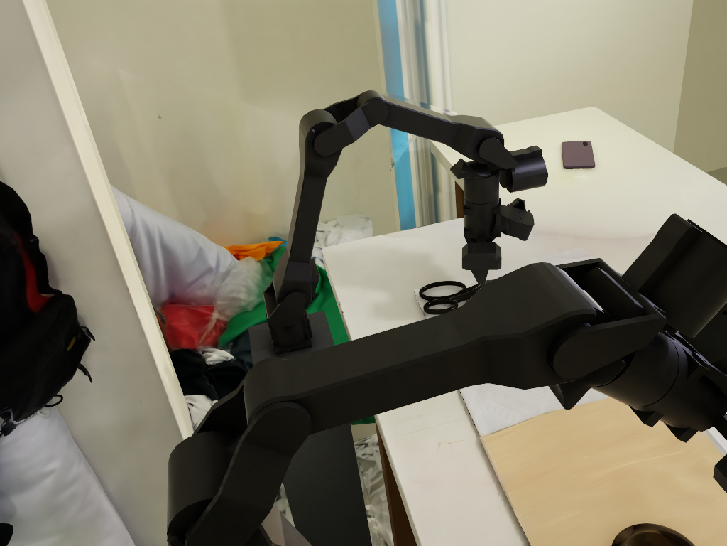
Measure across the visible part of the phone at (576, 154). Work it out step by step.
True size ≈ 7.2 cm
Endpoints: (562, 155), (593, 154)
Apparent size = √((593 - 562)² + (155 - 154)²) = 31 px
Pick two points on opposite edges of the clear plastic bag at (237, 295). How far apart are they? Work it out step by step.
True size ≈ 19.3 cm
Endpoints: (225, 313), (256, 272)
Apparent size = √((256 - 225)² + (313 - 272)²) = 51 px
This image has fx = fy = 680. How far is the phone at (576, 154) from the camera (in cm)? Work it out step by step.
Distance from the camera = focal length × true size / apparent size = 680 × 7.2 / 31 = 157.9 cm
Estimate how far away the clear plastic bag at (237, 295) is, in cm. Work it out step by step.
Distance from the camera = focal length × true size / apparent size = 680 × 19.3 / 51 = 257.3 cm
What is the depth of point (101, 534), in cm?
154.5
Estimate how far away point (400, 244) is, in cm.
140.0
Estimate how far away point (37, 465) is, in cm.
139.3
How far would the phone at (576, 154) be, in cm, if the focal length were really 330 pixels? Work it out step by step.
Distance from the camera = focal length × true size / apparent size = 330 × 7.2 / 31 = 76.6 cm
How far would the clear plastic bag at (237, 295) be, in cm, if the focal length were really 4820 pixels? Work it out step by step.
Distance from the camera = focal length × true size / apparent size = 4820 × 19.3 / 51 = 1824.0 cm
